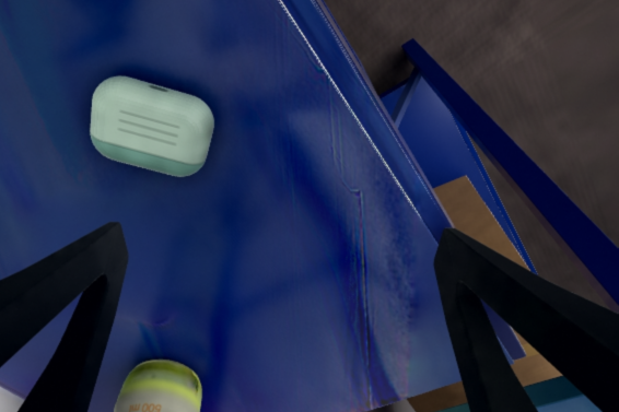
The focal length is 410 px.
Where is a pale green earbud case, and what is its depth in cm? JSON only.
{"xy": [138, 140], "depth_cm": 20.7}
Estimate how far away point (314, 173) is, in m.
0.238
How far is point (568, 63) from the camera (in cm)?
95.2
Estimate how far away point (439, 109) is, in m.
0.917
